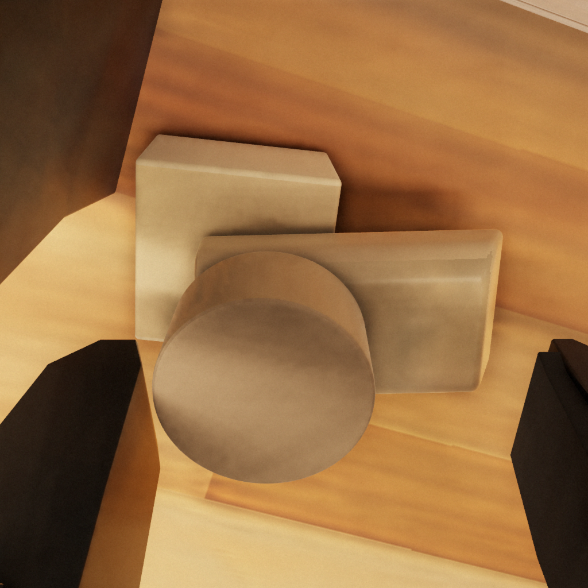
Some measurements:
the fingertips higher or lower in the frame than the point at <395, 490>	higher
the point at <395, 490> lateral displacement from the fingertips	right: 15 millimetres
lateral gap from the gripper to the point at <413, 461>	right: 18 millimetres
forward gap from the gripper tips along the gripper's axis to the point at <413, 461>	23 millimetres
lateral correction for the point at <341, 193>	right: 2 millimetres
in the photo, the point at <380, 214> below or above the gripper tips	above
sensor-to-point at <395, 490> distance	140 millimetres
